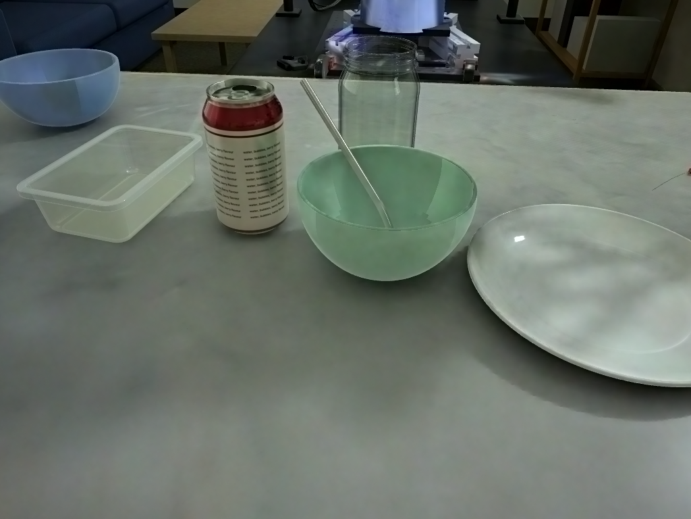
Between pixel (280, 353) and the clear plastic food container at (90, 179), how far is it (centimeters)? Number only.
29
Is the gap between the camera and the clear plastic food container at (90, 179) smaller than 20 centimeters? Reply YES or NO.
NO
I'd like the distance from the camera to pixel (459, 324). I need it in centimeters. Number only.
38
